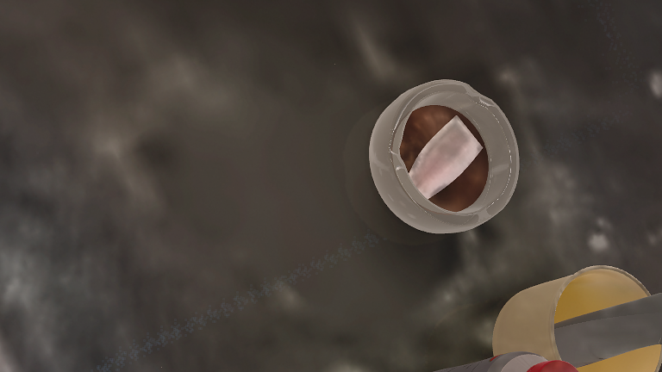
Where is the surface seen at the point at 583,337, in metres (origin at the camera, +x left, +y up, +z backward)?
(-0.171, -0.103, -1.377)

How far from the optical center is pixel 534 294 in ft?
4.596

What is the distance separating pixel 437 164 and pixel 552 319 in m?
0.142

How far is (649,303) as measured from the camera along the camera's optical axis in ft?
4.405

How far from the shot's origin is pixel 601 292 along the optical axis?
142.7 centimetres

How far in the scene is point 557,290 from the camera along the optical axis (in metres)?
1.374

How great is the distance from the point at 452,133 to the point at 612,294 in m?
0.158

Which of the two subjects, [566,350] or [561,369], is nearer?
[561,369]

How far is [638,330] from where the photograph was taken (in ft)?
4.368

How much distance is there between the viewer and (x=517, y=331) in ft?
4.576

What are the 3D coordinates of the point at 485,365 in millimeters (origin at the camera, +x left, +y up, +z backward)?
(-96, -112, -1268)

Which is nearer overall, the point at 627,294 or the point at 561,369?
the point at 561,369

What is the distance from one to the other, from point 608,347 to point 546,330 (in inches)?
1.70

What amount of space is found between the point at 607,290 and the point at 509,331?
0.076 metres

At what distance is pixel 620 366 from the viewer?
1.428 metres

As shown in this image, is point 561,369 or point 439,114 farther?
point 439,114

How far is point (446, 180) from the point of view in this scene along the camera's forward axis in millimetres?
1419
